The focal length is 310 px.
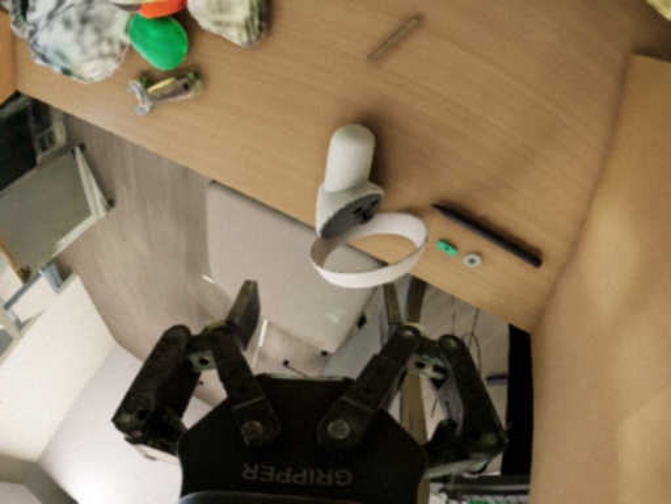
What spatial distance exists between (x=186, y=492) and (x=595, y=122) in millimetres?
333

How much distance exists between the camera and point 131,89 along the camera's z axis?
11.48 inches

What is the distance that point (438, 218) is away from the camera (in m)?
0.296

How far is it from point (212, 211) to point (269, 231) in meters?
0.152

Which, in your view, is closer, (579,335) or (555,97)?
(555,97)

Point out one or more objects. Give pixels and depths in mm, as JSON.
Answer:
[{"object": "controller", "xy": [344, 183], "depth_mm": 259}, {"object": "pen", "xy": [502, 242], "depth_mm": 275}, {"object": "thin brown stick", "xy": [412, 20], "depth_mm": 185}]

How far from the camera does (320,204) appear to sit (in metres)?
0.275

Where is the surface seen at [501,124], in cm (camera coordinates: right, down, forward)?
(13.6, -10.5, 21.8)

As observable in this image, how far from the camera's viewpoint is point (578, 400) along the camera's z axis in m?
0.184

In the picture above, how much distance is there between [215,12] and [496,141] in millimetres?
273

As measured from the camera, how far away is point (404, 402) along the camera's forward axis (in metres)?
0.328

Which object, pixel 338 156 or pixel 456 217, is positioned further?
pixel 456 217

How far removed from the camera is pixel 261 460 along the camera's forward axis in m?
0.080

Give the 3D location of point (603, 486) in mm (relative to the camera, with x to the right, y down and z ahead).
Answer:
(173, 151, 107)

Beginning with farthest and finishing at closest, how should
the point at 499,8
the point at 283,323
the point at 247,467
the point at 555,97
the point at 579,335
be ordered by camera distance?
1. the point at 283,323
2. the point at 579,335
3. the point at 555,97
4. the point at 499,8
5. the point at 247,467

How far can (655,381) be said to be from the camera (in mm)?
100

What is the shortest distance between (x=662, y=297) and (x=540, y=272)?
0.592ft

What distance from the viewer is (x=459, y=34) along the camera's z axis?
185 mm
